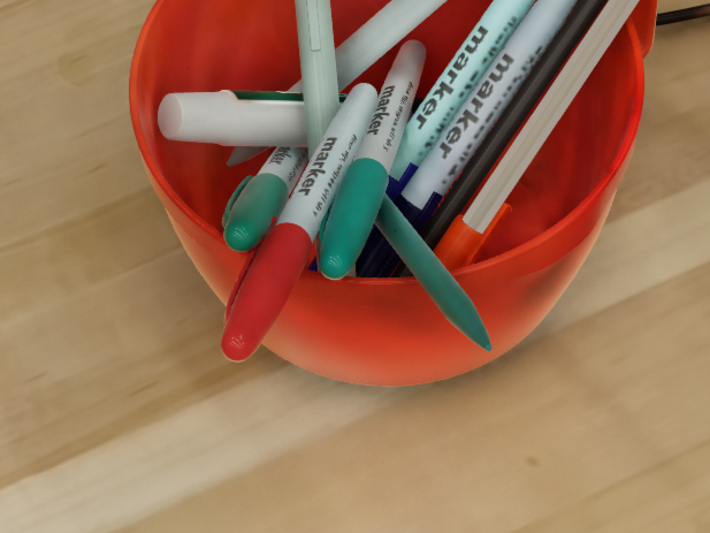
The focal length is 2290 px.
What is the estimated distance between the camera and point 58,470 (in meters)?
0.65

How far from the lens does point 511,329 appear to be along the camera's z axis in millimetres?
629

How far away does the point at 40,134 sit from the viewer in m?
0.72

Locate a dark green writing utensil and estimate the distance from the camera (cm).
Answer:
(429, 276), 55.7 cm

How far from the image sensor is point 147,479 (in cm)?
64.4

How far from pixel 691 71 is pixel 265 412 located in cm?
18.0

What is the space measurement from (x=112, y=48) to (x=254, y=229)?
0.19 meters

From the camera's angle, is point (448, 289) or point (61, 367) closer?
point (448, 289)

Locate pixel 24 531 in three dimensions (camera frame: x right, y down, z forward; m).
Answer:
(-0.092, 0.074, 0.635)

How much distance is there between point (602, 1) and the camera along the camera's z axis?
0.63 m

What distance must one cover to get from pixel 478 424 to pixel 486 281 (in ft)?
0.24

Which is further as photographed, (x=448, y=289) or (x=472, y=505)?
(x=472, y=505)

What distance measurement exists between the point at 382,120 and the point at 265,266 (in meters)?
0.09

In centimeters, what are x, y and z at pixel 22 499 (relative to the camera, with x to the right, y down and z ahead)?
(-9.3, 6.5, 64.1)

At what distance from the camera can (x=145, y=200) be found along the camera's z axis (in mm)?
700

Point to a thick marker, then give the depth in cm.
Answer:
[239, 108], 63.5 cm

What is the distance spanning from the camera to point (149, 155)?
1.989ft

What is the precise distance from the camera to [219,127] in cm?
63.2

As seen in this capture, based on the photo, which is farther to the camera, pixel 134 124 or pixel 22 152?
pixel 22 152
